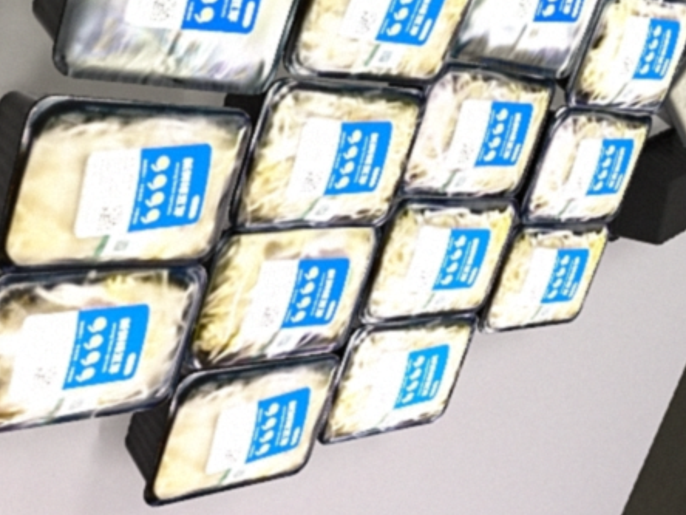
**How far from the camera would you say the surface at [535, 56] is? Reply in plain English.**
About 115.2cm from the camera.

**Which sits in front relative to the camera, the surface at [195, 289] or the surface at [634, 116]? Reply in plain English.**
The nearer one is the surface at [195, 289].

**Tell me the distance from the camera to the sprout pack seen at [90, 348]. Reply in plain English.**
I'd say 92.3cm.

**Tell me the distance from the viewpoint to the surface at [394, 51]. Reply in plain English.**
That's 101.1cm.

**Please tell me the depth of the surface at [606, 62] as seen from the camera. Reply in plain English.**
That's 121.9cm.

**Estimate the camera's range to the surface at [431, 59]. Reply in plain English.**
Maybe 104.9cm.

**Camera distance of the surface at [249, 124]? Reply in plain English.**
Roughly 95.0cm from the viewpoint.

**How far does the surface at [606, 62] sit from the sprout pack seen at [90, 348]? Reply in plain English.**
approx 56.5cm

